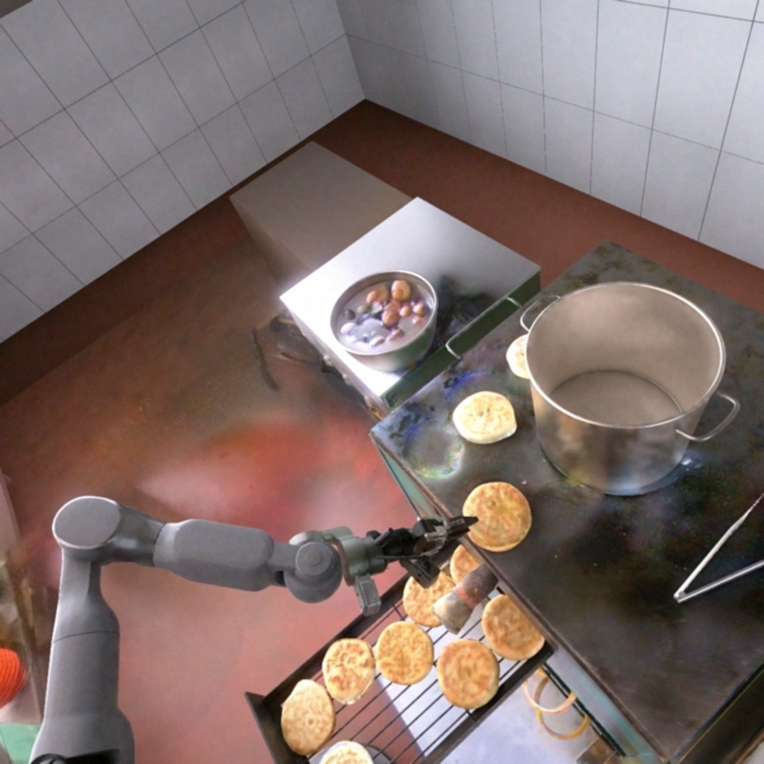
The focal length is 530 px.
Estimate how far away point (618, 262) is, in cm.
126.9
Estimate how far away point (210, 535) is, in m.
0.830
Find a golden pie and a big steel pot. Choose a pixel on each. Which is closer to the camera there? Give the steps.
Golden pie: pixel (499, 517), depth ~ 94.4 cm
Big steel pot: pixel (581, 351), depth ~ 106.9 cm
Compare the depths: 94.4 < 106.9
Answer: golden pie
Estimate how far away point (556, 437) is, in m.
0.920
